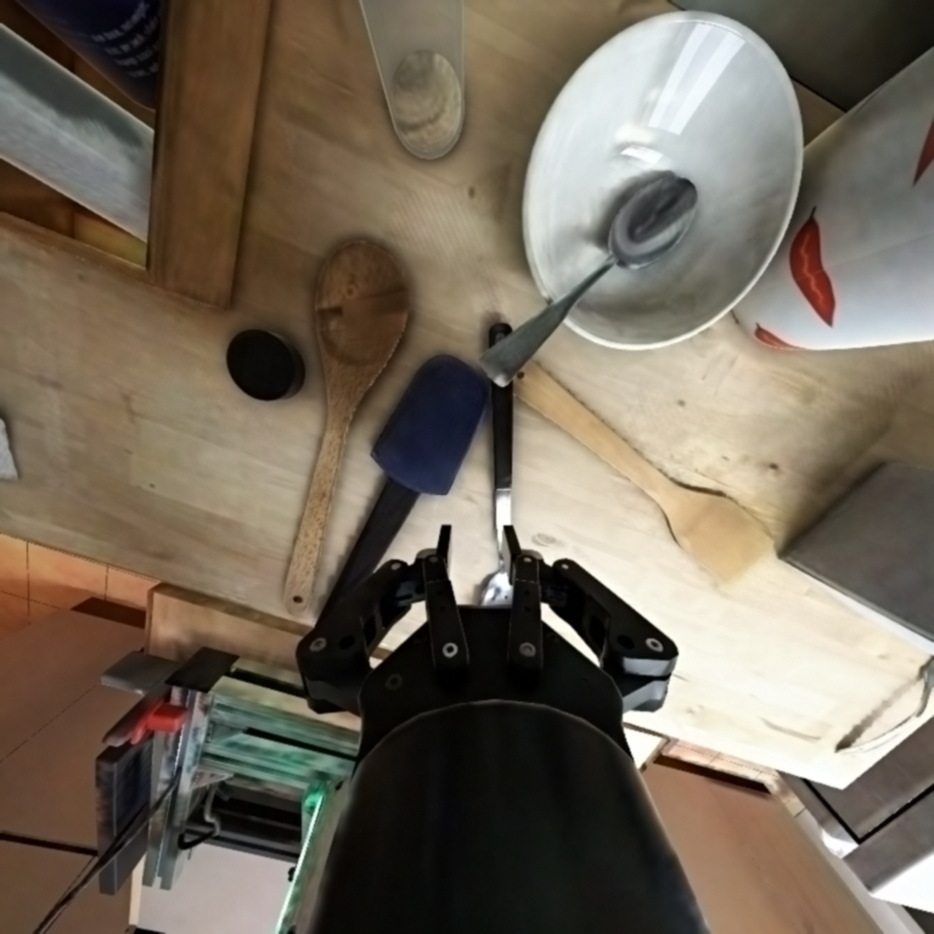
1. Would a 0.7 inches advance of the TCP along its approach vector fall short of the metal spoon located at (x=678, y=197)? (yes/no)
yes
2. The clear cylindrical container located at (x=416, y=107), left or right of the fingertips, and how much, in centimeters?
3.4 centimeters to the left
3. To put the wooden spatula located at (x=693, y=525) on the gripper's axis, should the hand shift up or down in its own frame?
down
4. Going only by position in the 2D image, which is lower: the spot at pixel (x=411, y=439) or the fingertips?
the fingertips
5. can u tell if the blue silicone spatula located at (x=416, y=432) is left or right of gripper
left
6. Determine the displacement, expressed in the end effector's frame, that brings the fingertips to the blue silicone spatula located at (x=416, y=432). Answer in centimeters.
4.8 centimeters to the left; 6.7 centimeters up; 4.8 centimeters forward
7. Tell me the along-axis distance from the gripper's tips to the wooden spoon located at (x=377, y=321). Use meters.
approximately 0.051 meters
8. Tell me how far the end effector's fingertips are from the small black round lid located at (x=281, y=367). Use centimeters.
approximately 19.0 centimeters
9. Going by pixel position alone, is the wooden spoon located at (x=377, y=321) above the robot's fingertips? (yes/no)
yes
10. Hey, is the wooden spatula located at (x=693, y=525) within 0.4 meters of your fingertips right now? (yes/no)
yes
